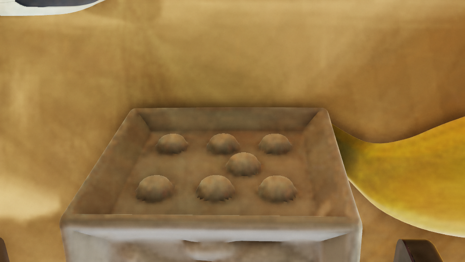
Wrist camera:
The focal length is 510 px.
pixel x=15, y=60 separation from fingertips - 7.5 centimeters.
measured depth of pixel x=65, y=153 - 15.2 centimeters.
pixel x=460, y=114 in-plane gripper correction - Right 7.2 centimeters, up 1.7 centimeters.
